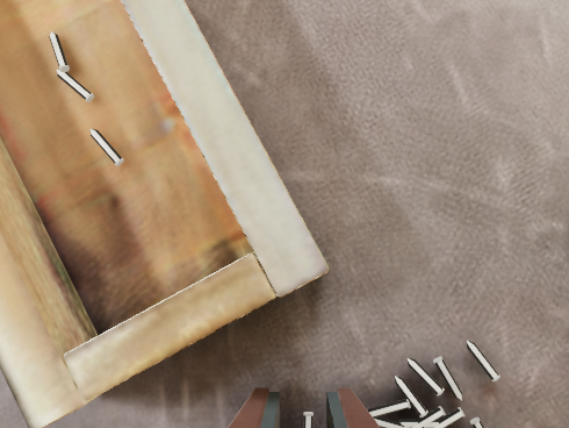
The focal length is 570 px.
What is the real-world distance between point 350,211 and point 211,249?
4.5 centimetres

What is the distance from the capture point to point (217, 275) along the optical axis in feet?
0.47

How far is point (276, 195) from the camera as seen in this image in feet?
0.47

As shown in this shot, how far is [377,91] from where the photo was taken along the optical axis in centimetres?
18.3

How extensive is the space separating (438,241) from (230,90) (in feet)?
0.27

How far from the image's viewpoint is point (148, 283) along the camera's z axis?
0.563 feet

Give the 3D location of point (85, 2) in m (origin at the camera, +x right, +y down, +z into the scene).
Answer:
(-0.062, -0.066, 0.179)

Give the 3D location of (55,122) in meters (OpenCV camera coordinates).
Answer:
(-0.070, -0.028, 0.176)

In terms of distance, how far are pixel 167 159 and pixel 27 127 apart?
0.146 ft

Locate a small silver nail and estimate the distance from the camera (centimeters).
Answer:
(307, 423), 17.3 centimeters

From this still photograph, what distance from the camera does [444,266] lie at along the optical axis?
0.585 ft

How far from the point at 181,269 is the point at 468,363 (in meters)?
0.09

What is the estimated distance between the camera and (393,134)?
0.598 feet

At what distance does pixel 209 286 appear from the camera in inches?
5.60

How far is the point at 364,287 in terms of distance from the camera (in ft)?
0.58
